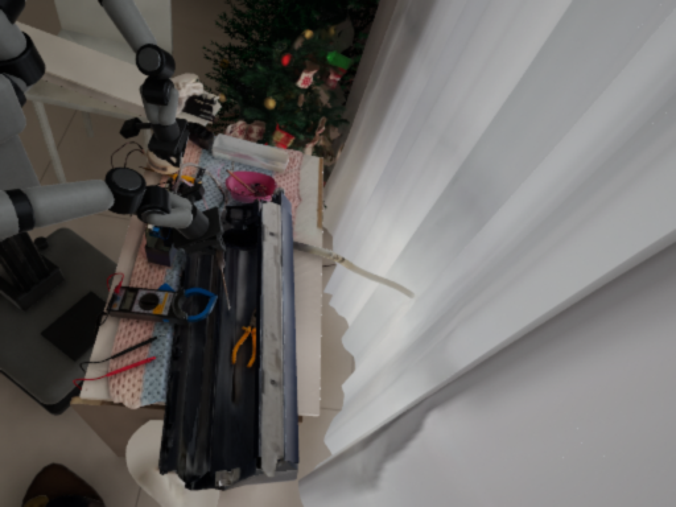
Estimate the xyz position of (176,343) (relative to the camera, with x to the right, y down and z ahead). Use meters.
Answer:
(-0.353, 0.197, 1.018)

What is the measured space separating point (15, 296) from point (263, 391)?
1048 mm

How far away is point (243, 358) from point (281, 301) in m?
0.170

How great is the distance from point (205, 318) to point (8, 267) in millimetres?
696

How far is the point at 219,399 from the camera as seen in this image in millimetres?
964

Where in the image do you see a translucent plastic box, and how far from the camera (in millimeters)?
(221, 143), 1306 millimeters

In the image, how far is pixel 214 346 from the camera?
1.043 meters

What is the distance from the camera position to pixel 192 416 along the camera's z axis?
0.946 m

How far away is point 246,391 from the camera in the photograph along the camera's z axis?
3.277 ft

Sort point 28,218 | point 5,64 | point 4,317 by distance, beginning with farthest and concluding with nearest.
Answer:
point 4,317 > point 5,64 > point 28,218

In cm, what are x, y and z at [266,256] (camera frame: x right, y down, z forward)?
(-15.6, 0.7, 101.2)

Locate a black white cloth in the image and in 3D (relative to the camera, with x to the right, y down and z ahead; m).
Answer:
[190, 104], at (-0.464, -0.469, 1.473)

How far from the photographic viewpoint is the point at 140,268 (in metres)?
1.099

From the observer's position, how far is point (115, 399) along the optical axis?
3.092 feet

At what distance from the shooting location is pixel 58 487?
1396 millimetres

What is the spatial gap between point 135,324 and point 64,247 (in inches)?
32.81

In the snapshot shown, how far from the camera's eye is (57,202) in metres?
0.702

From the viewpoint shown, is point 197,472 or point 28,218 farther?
point 197,472

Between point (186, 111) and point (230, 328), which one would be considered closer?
point (230, 328)
